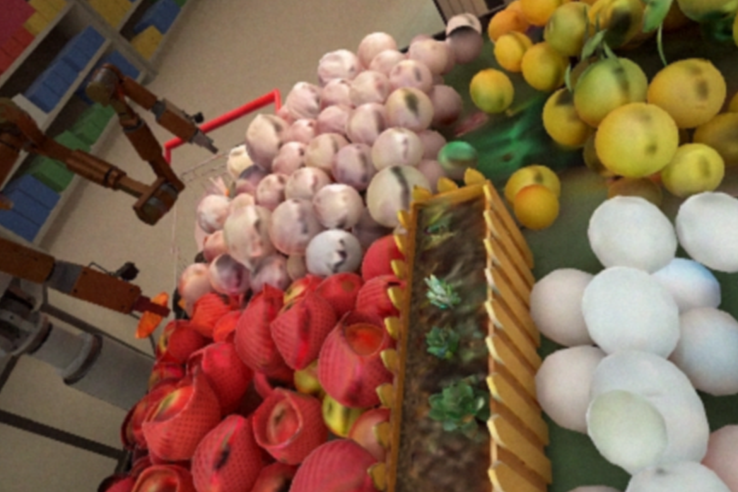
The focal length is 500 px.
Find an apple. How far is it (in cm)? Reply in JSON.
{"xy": [287, 434], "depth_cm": 58.0}
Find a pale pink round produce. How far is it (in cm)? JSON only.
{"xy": [294, 222], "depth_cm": 77.4}
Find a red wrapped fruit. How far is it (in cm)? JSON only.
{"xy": [327, 474], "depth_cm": 43.6}
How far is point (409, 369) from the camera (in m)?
0.513
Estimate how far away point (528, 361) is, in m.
0.537
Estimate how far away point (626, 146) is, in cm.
55.7
